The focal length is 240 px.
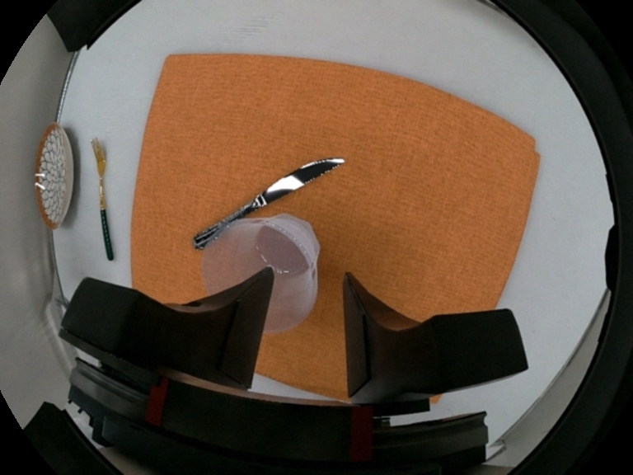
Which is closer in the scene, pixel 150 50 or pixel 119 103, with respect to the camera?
pixel 150 50

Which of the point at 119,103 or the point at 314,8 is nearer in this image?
the point at 314,8

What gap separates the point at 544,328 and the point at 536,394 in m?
0.19

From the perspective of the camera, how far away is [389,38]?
0.18 m

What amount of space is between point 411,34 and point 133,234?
0.40 meters

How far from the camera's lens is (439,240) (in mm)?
220

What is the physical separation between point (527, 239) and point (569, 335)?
0.25 metres

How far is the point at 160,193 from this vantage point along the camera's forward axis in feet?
0.78

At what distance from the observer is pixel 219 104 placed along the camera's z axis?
21.5 cm

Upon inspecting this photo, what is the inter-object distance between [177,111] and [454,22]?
0.33m

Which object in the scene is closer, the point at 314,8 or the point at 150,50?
the point at 314,8

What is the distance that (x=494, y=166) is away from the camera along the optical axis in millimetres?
190

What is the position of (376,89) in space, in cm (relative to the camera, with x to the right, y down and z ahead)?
(5.6, -13.9, 19.3)

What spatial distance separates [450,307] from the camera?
22.5 centimetres

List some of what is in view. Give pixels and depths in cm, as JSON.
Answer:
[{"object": "white patterned plate", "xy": [47, 183], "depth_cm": 27.3}, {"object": "gold fork", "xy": [108, 249], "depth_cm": 27.6}, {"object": "silver table knife", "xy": [201, 241], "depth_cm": 24.6}]

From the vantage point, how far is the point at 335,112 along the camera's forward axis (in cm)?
20.5

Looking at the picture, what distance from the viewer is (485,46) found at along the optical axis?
164 mm

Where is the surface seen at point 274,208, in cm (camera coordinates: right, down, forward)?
(-4.2, -2.9, 23.4)
